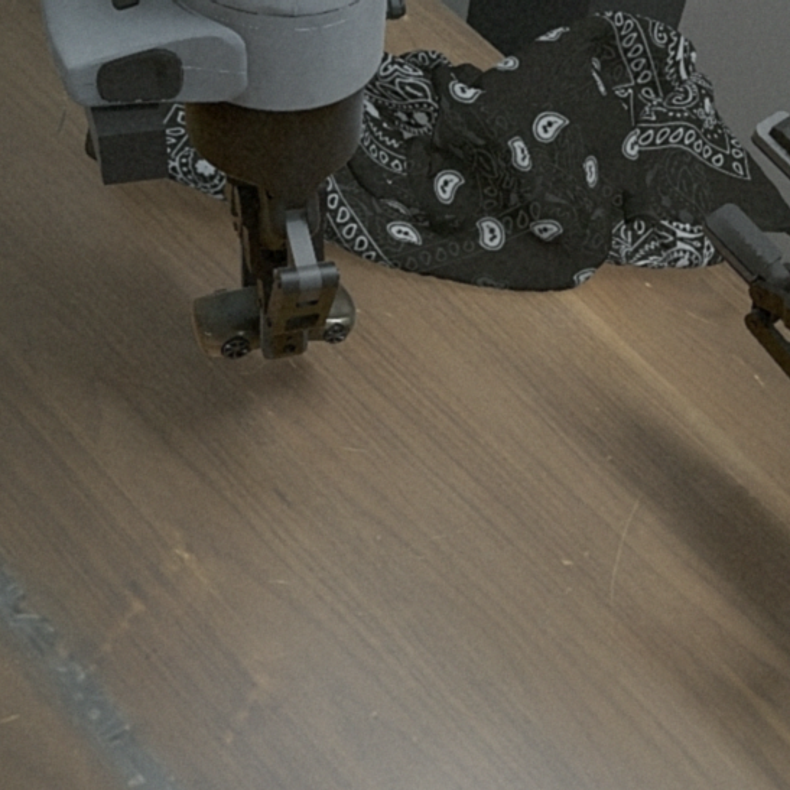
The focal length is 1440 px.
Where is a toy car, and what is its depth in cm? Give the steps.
Location: (234, 337)
Edges: (224, 288), (228, 358)
Size in the image = √((228 − 224)² + (358 − 288)²) = 70 px
Real size ≈ 3.5 cm
Distance = focal length × real size ÷ size in the image = 1440 × 3.5 ÷ 70 = 72.0 cm
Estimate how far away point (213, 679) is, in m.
0.663
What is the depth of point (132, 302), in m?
0.787
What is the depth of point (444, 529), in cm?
73.8
